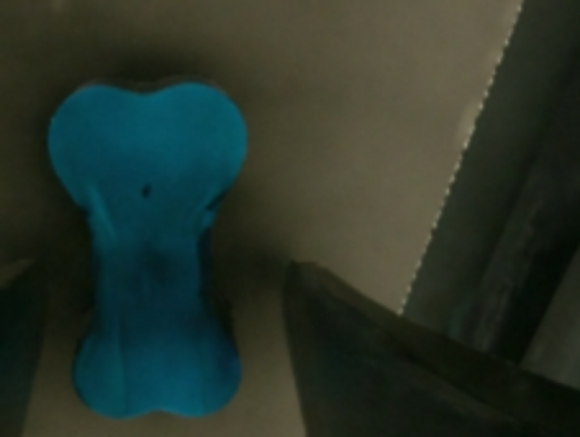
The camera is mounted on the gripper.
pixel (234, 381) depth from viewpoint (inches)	4.7
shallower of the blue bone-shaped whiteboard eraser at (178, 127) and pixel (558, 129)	blue bone-shaped whiteboard eraser at (178, 127)
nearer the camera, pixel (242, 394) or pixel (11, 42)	pixel (11, 42)
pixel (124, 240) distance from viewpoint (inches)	4.0
